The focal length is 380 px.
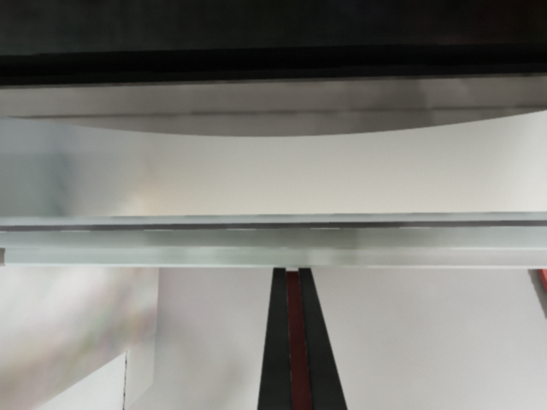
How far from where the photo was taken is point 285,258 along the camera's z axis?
12.8cm

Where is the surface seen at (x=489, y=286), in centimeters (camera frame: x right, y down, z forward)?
(58.4, 22.1, 103.8)

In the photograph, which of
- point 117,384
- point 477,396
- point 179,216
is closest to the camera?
point 179,216

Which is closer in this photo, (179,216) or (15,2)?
(179,216)

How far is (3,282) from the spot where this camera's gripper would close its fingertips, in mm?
522

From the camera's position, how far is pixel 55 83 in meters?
0.097

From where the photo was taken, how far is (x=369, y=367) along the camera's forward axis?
1.035m

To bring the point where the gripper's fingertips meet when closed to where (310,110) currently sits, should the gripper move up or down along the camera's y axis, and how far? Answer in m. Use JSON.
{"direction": "up", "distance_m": 0.055}

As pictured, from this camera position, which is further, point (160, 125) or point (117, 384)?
point (117, 384)

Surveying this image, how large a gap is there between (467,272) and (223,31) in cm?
111.9

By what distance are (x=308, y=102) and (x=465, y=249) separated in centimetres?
7.9

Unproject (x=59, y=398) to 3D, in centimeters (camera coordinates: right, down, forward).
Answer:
(-35.8, 32.4, 64.1)

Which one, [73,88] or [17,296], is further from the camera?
[17,296]

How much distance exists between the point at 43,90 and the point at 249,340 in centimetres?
105.0

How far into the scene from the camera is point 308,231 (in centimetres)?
12.7

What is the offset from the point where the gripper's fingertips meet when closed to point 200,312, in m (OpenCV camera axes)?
(-0.212, 0.266, 0.930)

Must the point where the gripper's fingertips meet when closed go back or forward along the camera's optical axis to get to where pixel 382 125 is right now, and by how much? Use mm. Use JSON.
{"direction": "back", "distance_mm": 60}

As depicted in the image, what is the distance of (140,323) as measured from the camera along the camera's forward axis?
3.171ft

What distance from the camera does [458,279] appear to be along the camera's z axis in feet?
3.425

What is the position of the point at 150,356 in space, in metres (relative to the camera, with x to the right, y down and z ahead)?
(-0.334, 0.413, 1.044)

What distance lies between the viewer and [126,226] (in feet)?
0.346

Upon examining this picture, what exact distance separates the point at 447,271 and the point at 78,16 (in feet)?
3.649

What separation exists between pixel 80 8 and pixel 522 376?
1.260 meters

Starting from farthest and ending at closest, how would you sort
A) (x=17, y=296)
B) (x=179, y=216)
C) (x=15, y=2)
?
(x=17, y=296), (x=15, y=2), (x=179, y=216)

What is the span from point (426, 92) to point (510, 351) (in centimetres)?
118.3

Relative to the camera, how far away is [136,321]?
94.0 cm

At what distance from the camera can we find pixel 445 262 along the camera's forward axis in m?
0.127
